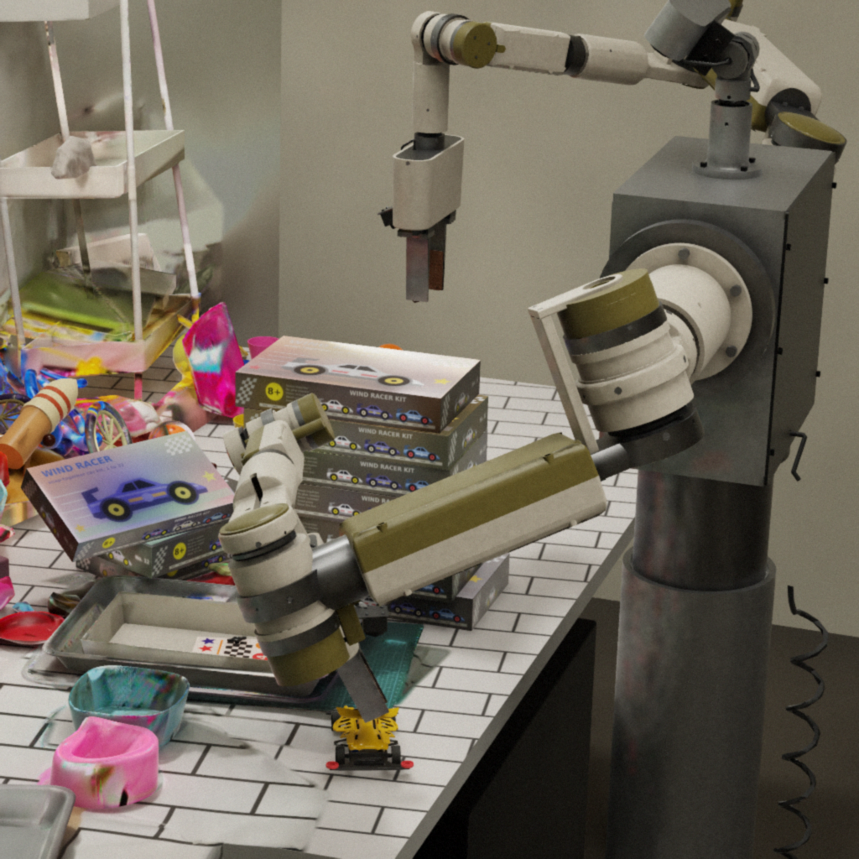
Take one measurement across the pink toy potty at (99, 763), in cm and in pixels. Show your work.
True size ≈ 10.5 cm
Edges: (52, 757), (157, 771)
Apparent size = √((157 - 52)² + (771 - 757)²) = 106 px
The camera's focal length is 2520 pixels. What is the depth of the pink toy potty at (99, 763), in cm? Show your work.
Depth = focal length × true size / apparent size = 2520 × 10.5 / 106 = 249.6 cm
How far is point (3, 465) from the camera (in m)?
3.055
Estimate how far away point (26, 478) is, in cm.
290.0
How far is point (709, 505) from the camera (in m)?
2.482
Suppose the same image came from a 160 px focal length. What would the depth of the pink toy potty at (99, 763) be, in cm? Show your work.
Depth = focal length × true size / apparent size = 160 × 10.5 / 106 = 15.8 cm
